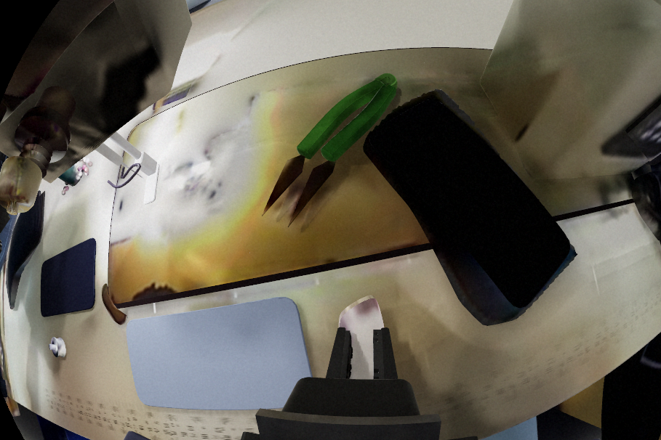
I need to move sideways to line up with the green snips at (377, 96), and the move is 8 mm to the right.
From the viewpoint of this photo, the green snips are 177 mm away.
